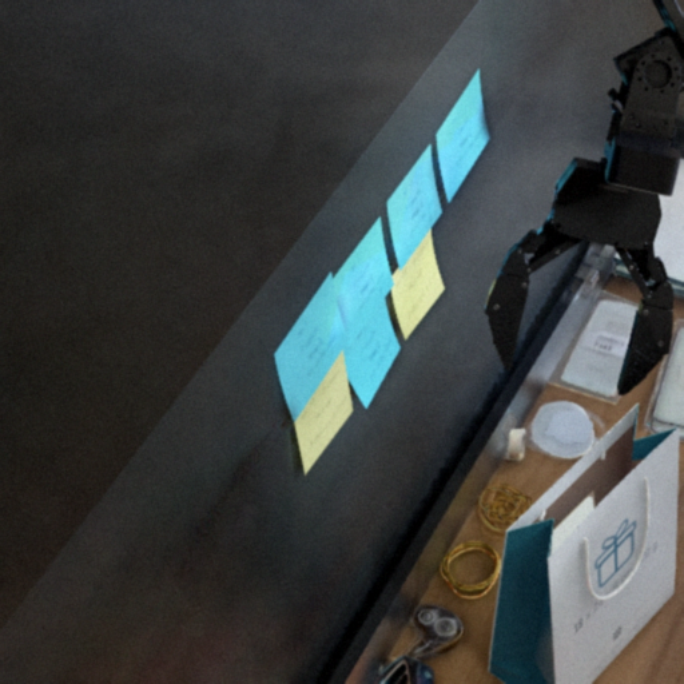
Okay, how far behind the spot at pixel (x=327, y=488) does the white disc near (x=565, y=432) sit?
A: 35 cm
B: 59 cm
A
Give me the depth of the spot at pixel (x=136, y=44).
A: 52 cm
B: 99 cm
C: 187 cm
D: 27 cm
B
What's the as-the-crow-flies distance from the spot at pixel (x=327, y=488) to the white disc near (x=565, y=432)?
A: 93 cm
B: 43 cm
B
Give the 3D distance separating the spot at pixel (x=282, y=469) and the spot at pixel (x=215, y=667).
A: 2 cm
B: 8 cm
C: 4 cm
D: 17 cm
D
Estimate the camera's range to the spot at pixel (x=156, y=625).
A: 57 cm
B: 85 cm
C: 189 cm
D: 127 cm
D
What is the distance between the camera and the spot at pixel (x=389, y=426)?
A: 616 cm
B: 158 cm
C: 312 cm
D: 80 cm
B
